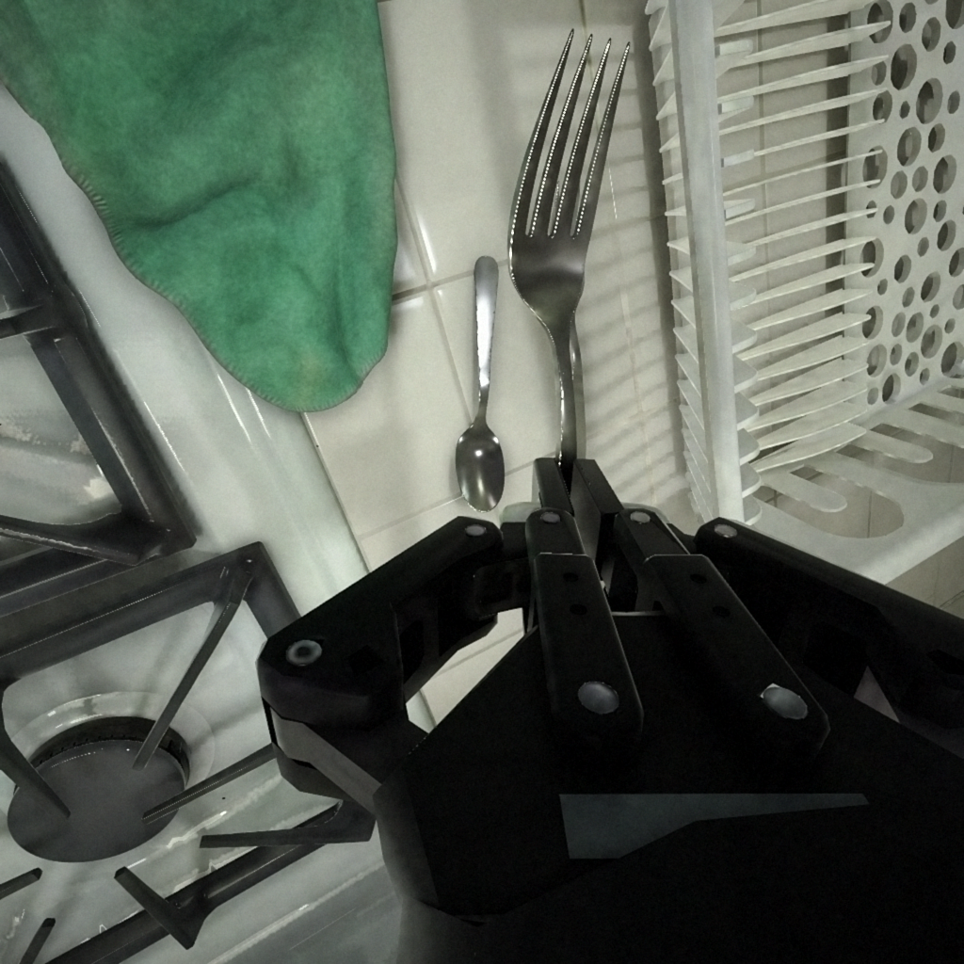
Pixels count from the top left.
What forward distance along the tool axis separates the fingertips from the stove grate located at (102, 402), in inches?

2.5 in

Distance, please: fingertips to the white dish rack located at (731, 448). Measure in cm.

8.8 cm

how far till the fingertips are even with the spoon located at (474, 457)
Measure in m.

0.116 m

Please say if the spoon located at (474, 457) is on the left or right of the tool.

left

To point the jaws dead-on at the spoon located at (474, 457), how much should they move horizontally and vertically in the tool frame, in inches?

left: 1.1 in, down: 1.6 in

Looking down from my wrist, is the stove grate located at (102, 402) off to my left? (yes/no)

yes

